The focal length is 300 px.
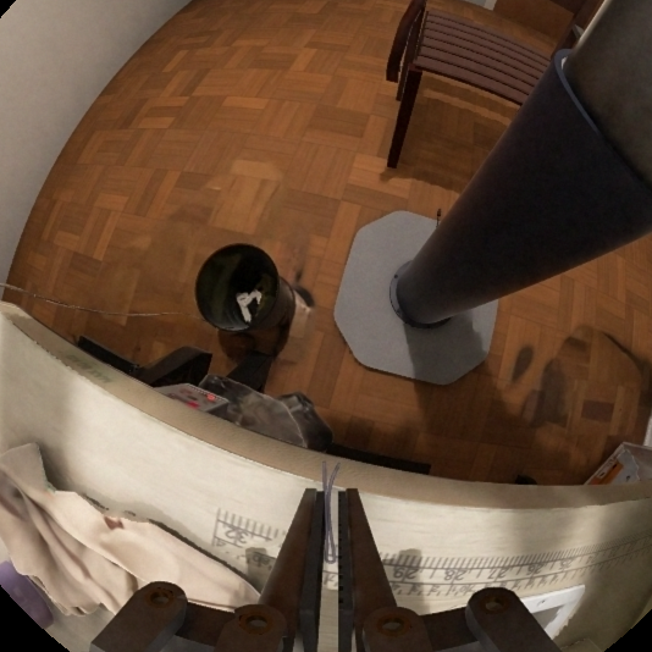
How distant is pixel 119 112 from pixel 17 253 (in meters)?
0.94

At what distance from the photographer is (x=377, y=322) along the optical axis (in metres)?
0.85

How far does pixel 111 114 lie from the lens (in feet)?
3.44

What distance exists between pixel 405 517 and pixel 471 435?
0.89 m

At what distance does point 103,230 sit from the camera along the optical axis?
0.97 meters

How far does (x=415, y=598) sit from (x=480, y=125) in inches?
55.25

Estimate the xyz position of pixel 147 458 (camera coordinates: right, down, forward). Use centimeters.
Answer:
(-8.0, 6.1, 11.1)

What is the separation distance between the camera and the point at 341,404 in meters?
0.86

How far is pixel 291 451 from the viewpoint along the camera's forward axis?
13.5cm

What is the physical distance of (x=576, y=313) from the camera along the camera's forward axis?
0.85 m

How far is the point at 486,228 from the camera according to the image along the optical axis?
0.983 feet

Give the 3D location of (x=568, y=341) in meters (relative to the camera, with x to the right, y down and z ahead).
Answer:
(0.864, 0.074, 0.843)

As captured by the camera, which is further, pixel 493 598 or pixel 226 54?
pixel 226 54

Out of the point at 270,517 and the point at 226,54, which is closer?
the point at 270,517

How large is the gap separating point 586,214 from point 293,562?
280 mm

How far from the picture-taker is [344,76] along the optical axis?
99.1 centimetres

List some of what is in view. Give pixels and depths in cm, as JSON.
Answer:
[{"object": "thin purple-grey strands", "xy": [326, 552], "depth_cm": 10.2}, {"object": "round black bin", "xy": [249, 271], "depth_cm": 84.5}, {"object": "wooden armchair", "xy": [440, 49], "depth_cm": 49.8}]
